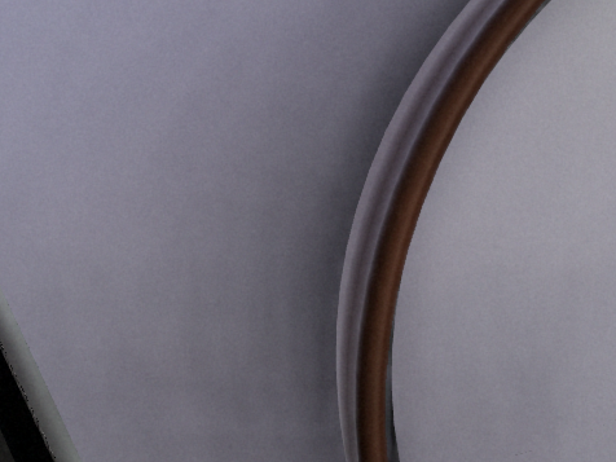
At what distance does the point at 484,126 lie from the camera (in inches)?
5.78

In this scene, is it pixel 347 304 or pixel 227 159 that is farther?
pixel 227 159

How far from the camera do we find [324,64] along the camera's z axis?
14.6cm

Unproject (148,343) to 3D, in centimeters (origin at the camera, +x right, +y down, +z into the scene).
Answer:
(-2.1, 1.5, 15.5)

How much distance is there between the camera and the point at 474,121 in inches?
5.77

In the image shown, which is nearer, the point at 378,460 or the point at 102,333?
the point at 378,460

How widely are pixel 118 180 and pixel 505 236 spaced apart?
5.1 centimetres

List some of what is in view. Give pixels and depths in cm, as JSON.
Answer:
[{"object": "brown headband", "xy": [427, 119], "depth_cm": 11.1}]

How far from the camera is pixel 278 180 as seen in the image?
150 millimetres

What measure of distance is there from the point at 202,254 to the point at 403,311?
0.090 ft

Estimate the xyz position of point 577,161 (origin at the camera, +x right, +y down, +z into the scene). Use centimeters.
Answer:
(3.5, -0.9, 14.7)

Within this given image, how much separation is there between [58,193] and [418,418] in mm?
56

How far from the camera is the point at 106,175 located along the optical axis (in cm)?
15.1

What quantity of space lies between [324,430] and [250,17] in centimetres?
5.5

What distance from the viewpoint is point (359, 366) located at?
0.367 ft

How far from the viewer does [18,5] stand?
147mm

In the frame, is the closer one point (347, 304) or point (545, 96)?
point (347, 304)

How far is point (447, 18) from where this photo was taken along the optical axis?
5.68 inches
